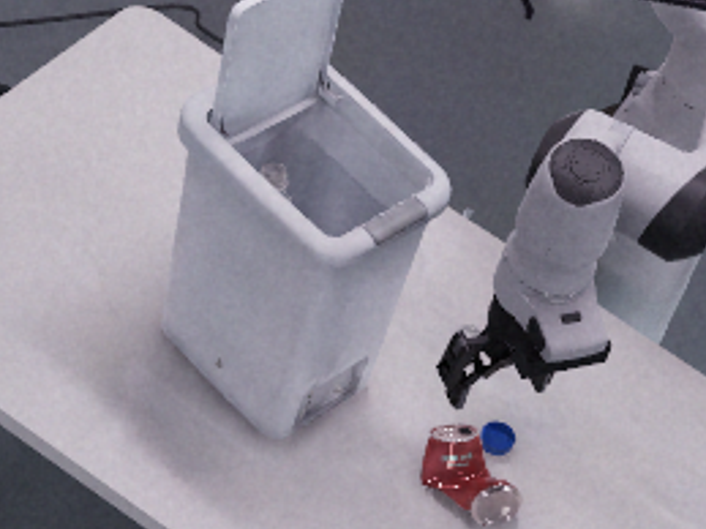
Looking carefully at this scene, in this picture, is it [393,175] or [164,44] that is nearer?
[393,175]

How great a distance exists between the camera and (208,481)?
245.8 cm

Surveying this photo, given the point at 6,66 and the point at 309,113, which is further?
the point at 6,66

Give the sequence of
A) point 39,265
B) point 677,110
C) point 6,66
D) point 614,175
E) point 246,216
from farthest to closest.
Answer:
point 6,66, point 677,110, point 39,265, point 246,216, point 614,175

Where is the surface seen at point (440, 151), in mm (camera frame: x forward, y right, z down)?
(3926, 149, -194)

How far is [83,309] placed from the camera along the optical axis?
257.6 centimetres

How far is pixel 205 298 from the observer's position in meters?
2.47

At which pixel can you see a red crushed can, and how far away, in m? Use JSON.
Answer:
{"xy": [453, 473], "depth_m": 2.498}

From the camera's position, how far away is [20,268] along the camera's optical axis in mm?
2596

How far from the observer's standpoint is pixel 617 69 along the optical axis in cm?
415.7

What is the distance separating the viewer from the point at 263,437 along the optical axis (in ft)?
8.23

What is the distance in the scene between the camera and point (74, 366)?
252.2 centimetres

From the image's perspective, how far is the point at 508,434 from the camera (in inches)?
101.45

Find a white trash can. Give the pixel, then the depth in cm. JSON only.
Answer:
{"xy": [361, 235], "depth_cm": 226.9}

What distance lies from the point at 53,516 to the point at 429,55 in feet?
3.97

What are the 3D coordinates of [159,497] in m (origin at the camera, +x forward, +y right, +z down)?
(2.432, -0.203, 0.244)

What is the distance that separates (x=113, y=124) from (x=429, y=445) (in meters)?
0.59

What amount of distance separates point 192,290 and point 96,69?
0.45m

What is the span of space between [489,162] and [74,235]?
1.41 metres
